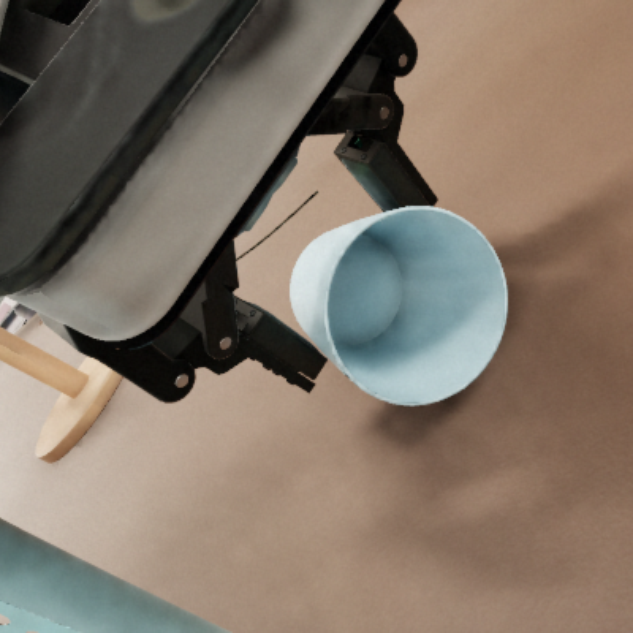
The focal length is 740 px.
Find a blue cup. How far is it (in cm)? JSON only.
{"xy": [397, 296], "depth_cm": 34.4}
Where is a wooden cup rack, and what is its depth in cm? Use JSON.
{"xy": [87, 388], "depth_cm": 68.8}
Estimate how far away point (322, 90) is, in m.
0.148
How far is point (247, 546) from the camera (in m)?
0.332
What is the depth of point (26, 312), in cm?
146.6
